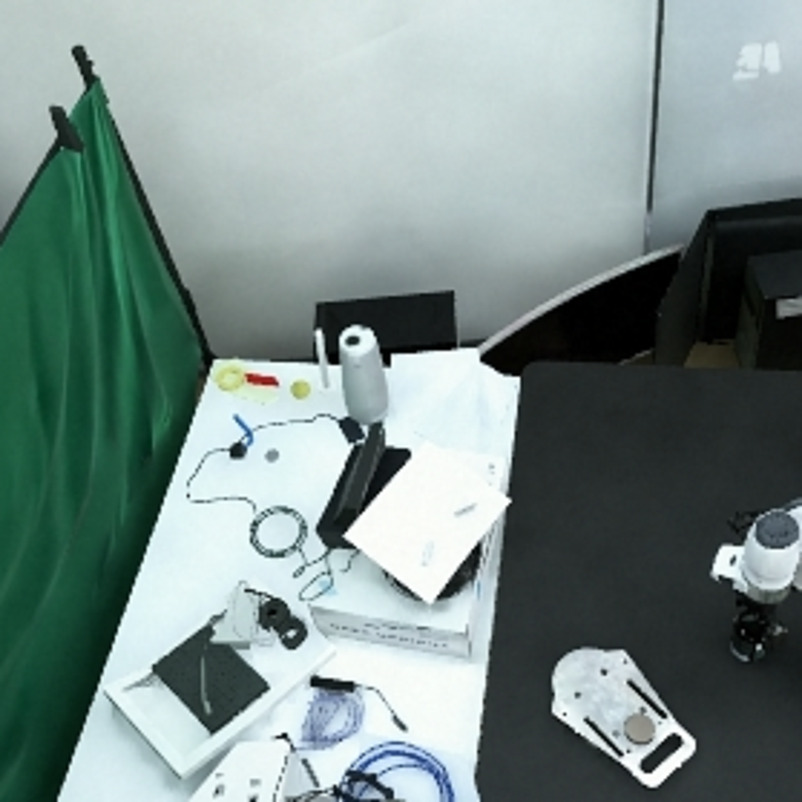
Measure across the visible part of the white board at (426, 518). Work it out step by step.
Actual size ≈ 21.1 cm
Edges: (385, 486), (468, 551)
Size in pixels = √((468 - 385)² + (551 - 486)²) = 105 px
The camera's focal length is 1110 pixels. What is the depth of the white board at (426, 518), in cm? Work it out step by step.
Depth = focal length · actual size / size in pixels = 1110 · 21.1 / 105 = 223.1 cm
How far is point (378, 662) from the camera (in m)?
2.269
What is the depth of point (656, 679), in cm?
213.5
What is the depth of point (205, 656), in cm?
227.0
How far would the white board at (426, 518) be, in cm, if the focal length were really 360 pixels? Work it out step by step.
Depth = focal length · actual size / size in pixels = 360 · 21.1 / 105 = 72.3 cm
